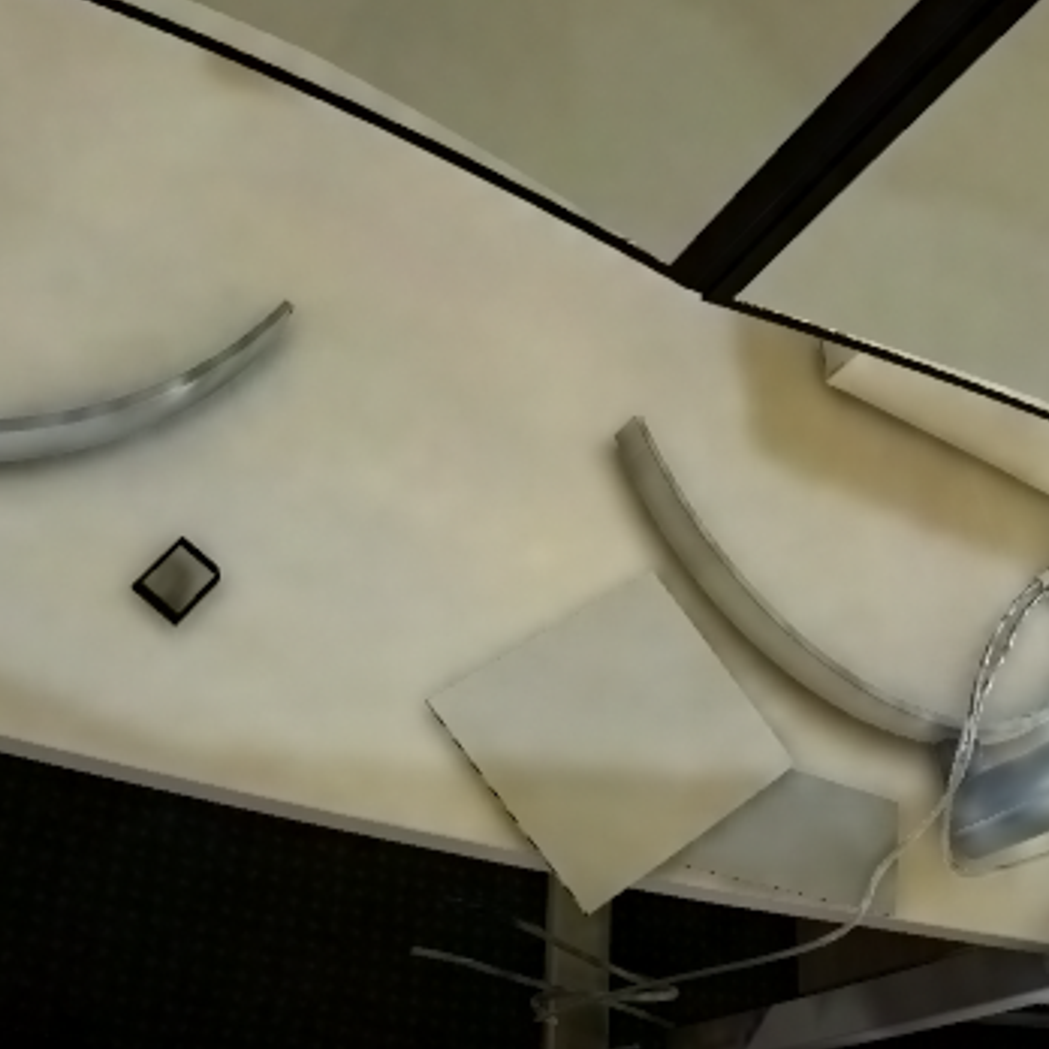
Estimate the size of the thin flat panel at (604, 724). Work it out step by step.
True size ≈ 11.5 cm
Endpoints: (539, 636), (690, 840)
Size in the image = sqrt((690 - 539)^2 + (840 - 636)^2) = 254 px
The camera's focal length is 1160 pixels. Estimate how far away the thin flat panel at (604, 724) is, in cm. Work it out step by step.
Distance from the camera = focal length * true size / size in the image = 1160 * 11.5 / 254 = 52.5 cm
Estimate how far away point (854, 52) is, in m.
0.28
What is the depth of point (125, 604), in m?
0.45
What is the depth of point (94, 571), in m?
0.45
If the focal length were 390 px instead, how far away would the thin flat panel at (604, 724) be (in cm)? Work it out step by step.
Distance from the camera = focal length * true size / size in the image = 390 * 11.5 / 254 = 17.7 cm
